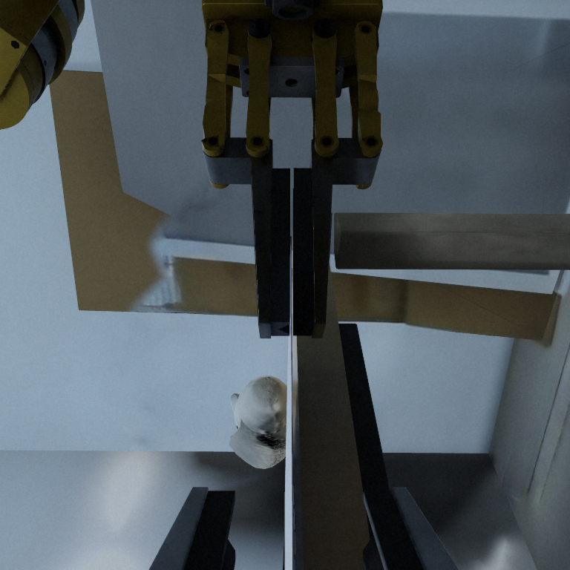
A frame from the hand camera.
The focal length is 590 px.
you're the gripper. is the spot at pixel (277, 332) less than 0.06 m from your fingertips? True or false?
false

left or right of the jaws: the spot at pixel (361, 545)
right

So is the spot at pixel (67, 8) left of the fingers, or right of them?
left

